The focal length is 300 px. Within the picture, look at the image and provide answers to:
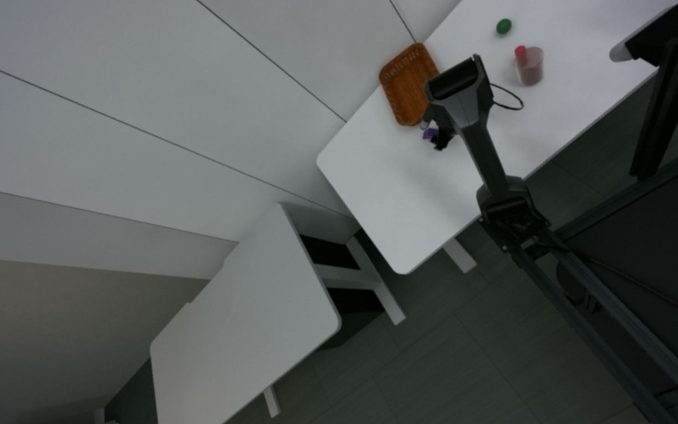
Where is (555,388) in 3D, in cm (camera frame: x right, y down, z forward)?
(89.2, 72.4, 124.7)

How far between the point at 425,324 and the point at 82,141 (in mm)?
1645

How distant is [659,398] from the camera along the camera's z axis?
0.559 metres

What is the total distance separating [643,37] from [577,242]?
0.438m

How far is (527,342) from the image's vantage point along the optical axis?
1.335 metres

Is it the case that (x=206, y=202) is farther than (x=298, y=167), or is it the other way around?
(x=298, y=167)

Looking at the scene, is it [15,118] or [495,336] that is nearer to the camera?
[15,118]

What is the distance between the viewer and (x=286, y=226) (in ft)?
4.459

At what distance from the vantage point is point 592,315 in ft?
3.460

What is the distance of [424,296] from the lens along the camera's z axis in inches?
64.60

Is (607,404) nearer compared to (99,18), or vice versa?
(99,18)

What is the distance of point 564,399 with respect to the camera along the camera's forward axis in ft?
4.014

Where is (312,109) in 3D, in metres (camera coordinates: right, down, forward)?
(-0.105, -0.401, 1.174)

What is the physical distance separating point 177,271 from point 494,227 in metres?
1.427

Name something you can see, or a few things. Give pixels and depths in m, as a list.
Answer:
- clear cup (532, 66): 0.886 m
- brown basket (412, 111): 1.094 m

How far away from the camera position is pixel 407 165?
1067 mm

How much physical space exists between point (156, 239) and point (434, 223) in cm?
115.0

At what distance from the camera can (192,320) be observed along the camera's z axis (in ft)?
5.360
